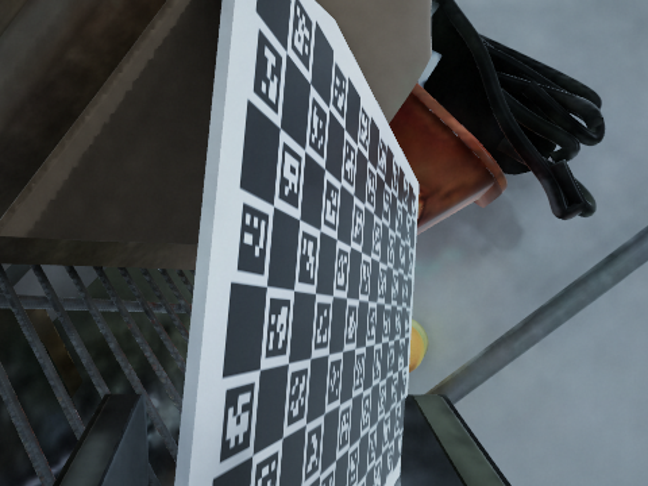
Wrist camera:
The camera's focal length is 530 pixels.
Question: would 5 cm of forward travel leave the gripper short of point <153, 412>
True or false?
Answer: true

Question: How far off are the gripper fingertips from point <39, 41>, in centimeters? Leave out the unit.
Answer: 10.9

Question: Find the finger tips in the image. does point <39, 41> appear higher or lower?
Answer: higher

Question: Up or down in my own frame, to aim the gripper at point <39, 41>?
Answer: up

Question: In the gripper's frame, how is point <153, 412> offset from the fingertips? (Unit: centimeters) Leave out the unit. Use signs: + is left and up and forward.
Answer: (4.3, -4.5, 8.8)

